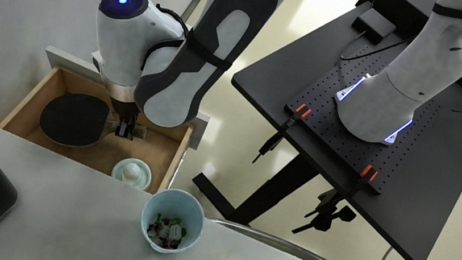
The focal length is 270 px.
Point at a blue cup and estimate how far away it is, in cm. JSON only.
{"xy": [177, 206], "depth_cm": 47.1}
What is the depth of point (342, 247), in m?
1.558
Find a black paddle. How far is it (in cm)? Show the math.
Location: (94, 116)
Endpoints: (47, 137), (105, 103)
Apparent size = sqrt((105 - 47)**2 + (137 - 103)**2) = 67 px
Real size ~ 16.1 cm
Distance = focal length * real size / apparent size = 270 * 16.1 / 67 = 64.9 cm
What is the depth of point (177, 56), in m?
0.344
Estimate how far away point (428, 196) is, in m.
0.680
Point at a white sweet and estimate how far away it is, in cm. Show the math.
Location: (175, 231)
Endpoints: (173, 248), (176, 218)
Apparent size = sqrt((176 - 173)**2 + (248 - 218)**2) = 30 px
Real size ~ 5.4 cm
Distance = focal length * real size / apparent size = 270 * 5.4 / 30 = 48.6 cm
